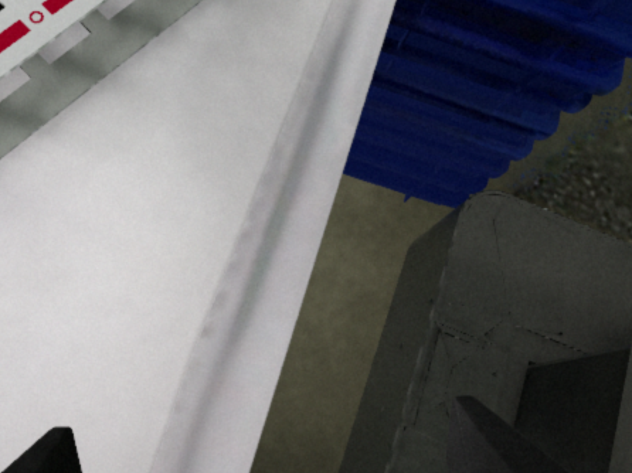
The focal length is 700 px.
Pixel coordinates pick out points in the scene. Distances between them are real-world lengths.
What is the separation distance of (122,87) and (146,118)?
12mm

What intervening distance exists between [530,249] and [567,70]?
0.240 meters

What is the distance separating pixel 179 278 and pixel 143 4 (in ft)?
0.272

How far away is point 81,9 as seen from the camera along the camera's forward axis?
161mm

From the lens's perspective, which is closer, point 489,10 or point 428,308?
point 489,10

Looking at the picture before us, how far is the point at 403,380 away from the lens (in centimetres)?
80.5

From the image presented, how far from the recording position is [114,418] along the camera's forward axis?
0.560 ft

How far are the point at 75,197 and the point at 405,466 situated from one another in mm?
640

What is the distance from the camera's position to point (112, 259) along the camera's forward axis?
0.181 meters

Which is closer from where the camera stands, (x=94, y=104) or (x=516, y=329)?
(x=94, y=104)

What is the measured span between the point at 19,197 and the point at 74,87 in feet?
0.114

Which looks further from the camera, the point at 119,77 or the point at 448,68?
the point at 448,68

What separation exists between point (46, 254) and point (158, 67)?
6.3cm

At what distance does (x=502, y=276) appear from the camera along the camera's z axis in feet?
2.743

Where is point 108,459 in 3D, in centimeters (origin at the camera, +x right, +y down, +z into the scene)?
(-5.1, 5.4, 16.8)

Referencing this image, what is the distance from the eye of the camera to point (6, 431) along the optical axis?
0.164 meters

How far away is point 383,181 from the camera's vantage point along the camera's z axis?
3.387 ft

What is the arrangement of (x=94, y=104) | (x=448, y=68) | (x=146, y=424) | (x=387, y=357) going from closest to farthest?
(x=146, y=424) → (x=94, y=104) → (x=448, y=68) → (x=387, y=357)

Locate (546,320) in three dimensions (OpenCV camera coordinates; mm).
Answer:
(267, 98, 833)

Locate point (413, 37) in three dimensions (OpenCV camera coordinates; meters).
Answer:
(0.099, -0.204, 0.720)

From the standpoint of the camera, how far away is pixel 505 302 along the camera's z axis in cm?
82.7

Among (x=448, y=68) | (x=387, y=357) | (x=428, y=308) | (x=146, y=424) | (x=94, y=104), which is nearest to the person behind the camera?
(x=146, y=424)

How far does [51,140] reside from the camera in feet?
0.612
